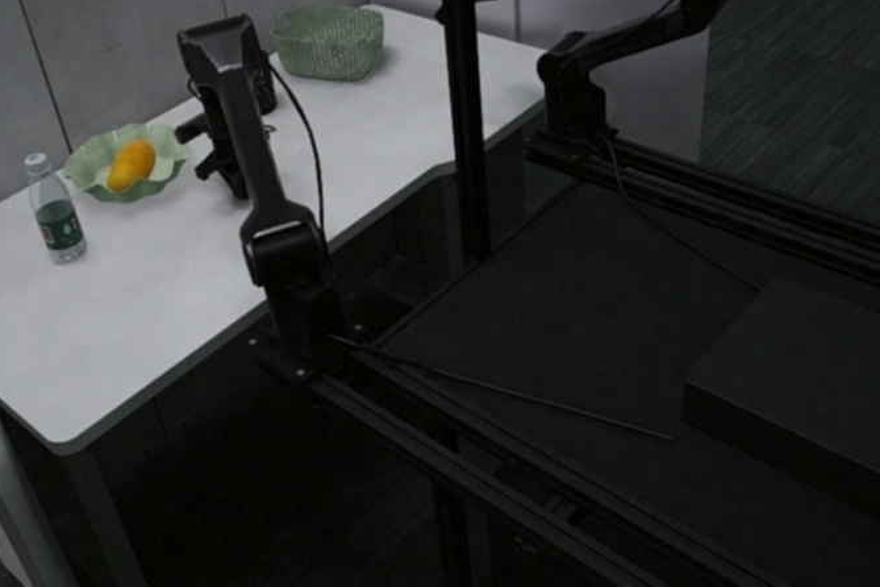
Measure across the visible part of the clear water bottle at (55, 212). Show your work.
Physical size ≈ 5.8 cm
Edge pixels: (37, 220), (74, 206)
Size in the image = √((74 − 37)² + (220 − 206)²) = 40 px
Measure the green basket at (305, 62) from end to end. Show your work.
Physical size ≈ 21.8 cm
Edge pixels: (272, 38), (382, 47)
Size in the image = √((382 − 272)² + (47 − 38)²) = 110 px
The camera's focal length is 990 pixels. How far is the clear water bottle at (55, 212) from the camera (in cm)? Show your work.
Distance = focal length × physical size ÷ size in the image = 990 × 5.8 ÷ 40 = 143.6 cm
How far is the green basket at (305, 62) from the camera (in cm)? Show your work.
Distance = focal length × physical size ÷ size in the image = 990 × 21.8 ÷ 110 = 196.2 cm
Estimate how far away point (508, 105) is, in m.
1.806
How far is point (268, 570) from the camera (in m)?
1.934
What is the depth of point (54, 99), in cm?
175.5
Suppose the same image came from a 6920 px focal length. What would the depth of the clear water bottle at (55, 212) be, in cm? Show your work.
Distance = focal length × physical size ÷ size in the image = 6920 × 5.8 ÷ 40 = 1003.4 cm
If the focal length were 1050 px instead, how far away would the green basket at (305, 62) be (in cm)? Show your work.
Distance = focal length × physical size ÷ size in the image = 1050 × 21.8 ÷ 110 = 208.1 cm
